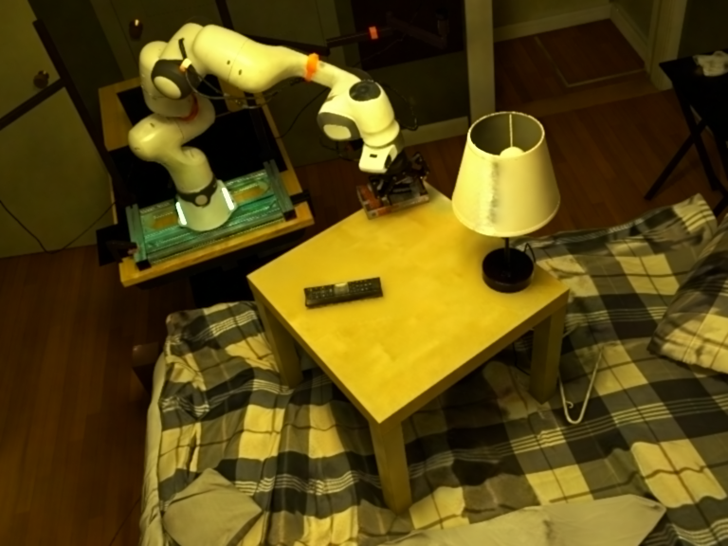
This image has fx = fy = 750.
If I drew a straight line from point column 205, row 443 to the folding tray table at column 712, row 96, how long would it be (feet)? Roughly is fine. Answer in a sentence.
My estimate is 7 ft.
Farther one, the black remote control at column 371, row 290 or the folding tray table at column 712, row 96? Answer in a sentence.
The farther one is the folding tray table.
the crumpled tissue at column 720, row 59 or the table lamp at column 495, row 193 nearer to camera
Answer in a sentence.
That would be the table lamp.
